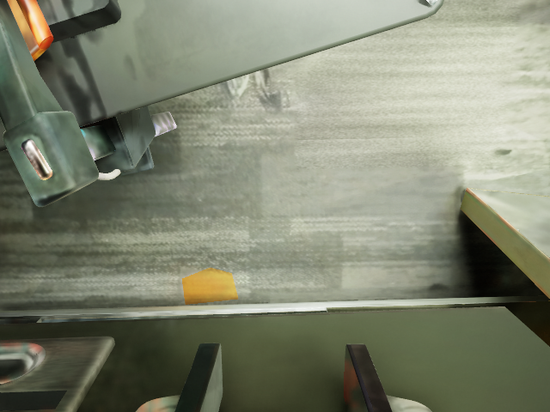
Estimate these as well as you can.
Question: 42 centimeters — is the point at column 324, row 213 closer than that to the camera? True or false?
Answer: false

Question: How far away does the point at column 142, row 338 sit from the point where this was shot? Measure in centimeters.
Answer: about 19.3 centimeters

Question: I want to know how far the point at column 75, row 324 is from the camera. Measure in centimeters.
Answer: about 20.5 centimeters

Question: Which is more close to camera, the point at column 440, row 226 or the point at column 3, row 321?
Answer: the point at column 3, row 321

Question: What's the distance from my viewpoint to the point at column 480, row 178? Measure in centimeters.
Answer: about 99.9 centimeters

Question: So how far is the point at column 3, row 321 from the point at column 324, row 213? Measure in centimeters.
Answer: about 70.5 centimeters

Question: how far away is the point at column 333, row 106 from the camera in this shot
Measure in centimeters.
Answer: about 94.8 centimeters

Question: Give the 3D distance separating the point at column 333, row 106 and the point at column 75, row 324. Measure in centimeters.
Answer: about 82.2 centimeters

